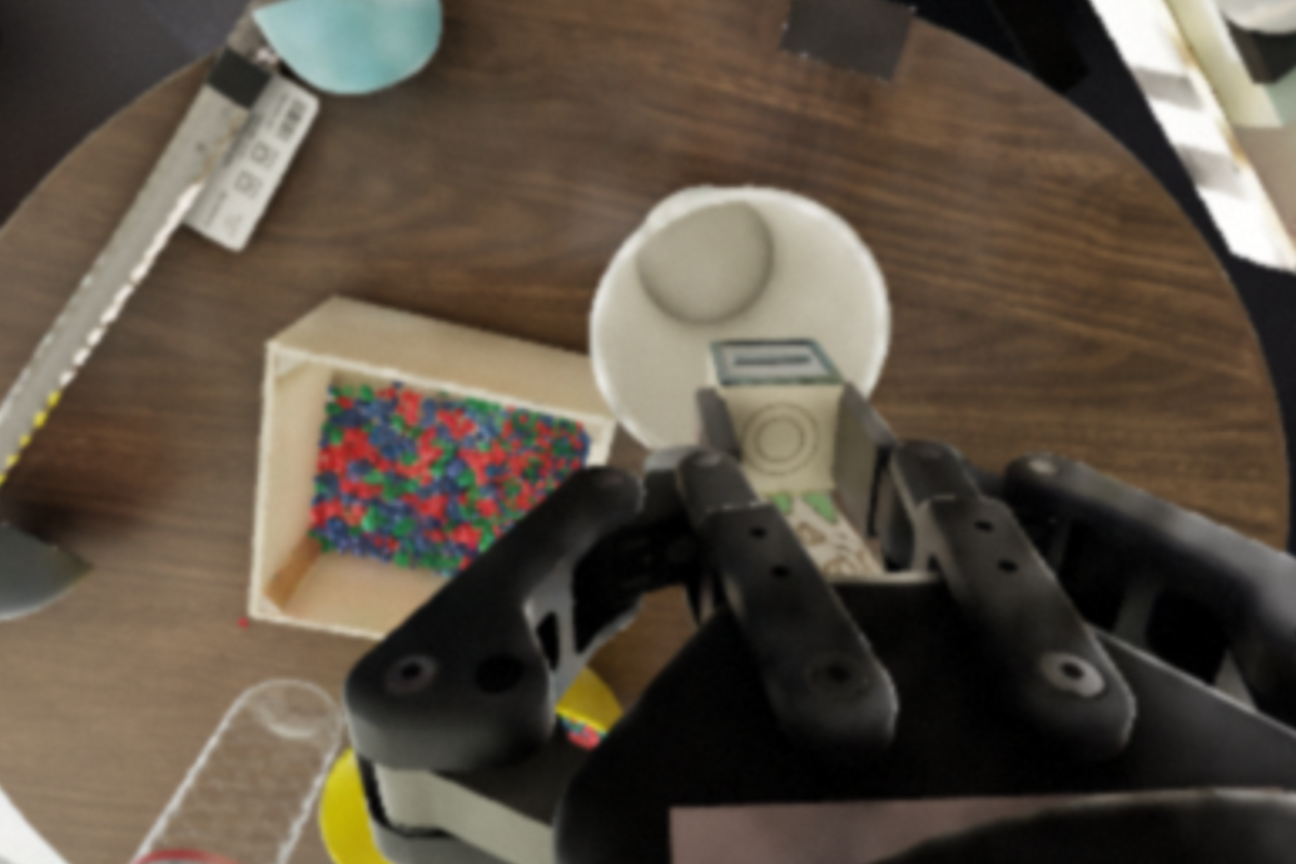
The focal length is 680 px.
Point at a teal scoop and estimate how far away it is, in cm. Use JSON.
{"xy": [366, 15], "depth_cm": 21.7}
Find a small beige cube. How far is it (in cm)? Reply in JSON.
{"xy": [771, 376], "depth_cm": 15.9}
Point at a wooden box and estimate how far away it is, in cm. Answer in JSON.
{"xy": [316, 601], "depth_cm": 30.9}
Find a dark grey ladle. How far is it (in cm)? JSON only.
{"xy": [232, 112], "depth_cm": 26.5}
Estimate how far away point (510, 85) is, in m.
0.28
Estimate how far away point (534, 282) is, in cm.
30.9
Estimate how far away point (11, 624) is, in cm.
36.8
